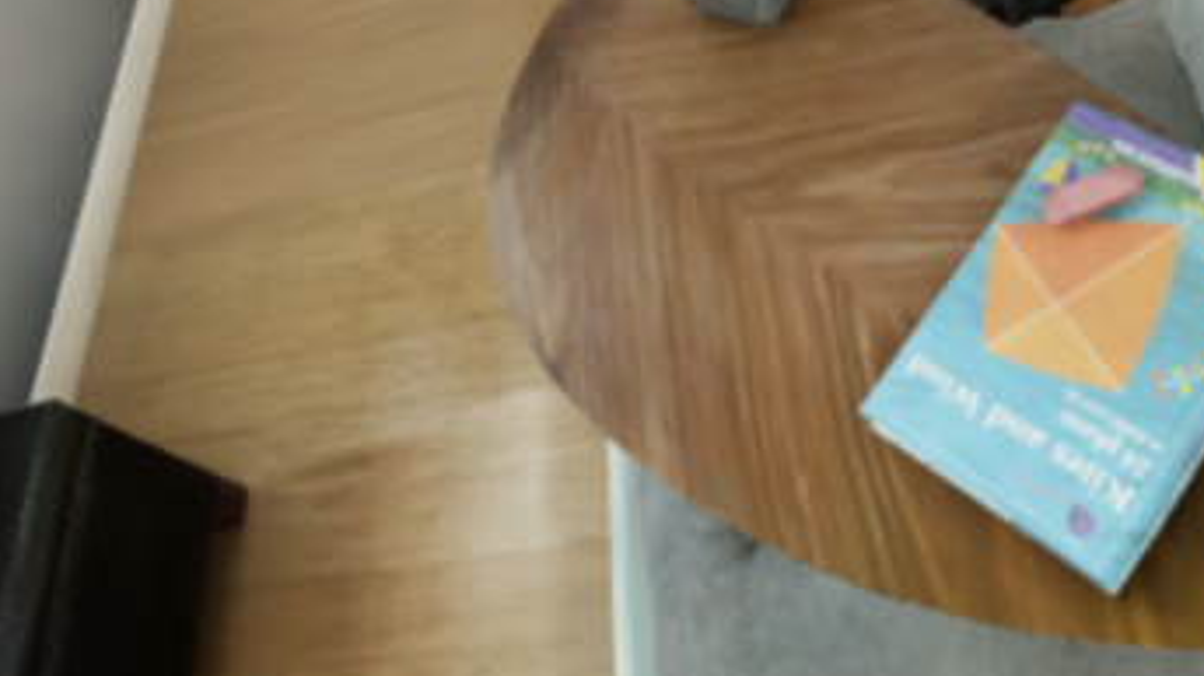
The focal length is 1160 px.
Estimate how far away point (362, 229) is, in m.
2.233
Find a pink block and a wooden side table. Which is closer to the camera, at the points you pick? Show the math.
Pink block: pixel (1128, 187), depth: about 65.7 cm
Wooden side table: pixel (778, 190), depth: about 78.6 cm
Compare the depths: 65.7 < 78.6
Closer to the camera: pink block
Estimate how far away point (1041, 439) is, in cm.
62.3
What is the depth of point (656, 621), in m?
1.214
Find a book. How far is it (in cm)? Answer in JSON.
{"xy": [1069, 355], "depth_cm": 63.8}
